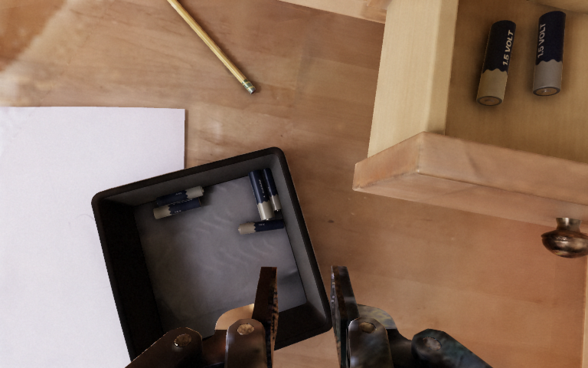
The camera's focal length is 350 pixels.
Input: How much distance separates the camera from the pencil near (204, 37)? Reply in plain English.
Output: Close to 14 inches.
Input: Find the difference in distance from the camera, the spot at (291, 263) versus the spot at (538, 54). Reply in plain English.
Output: 5 inches, approximately.
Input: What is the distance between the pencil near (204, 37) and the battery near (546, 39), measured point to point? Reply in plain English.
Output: Close to 12 inches.
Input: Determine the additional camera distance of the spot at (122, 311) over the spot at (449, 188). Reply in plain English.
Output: About 5 inches.
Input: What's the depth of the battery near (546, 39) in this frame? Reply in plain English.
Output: Its depth is about 8 inches.
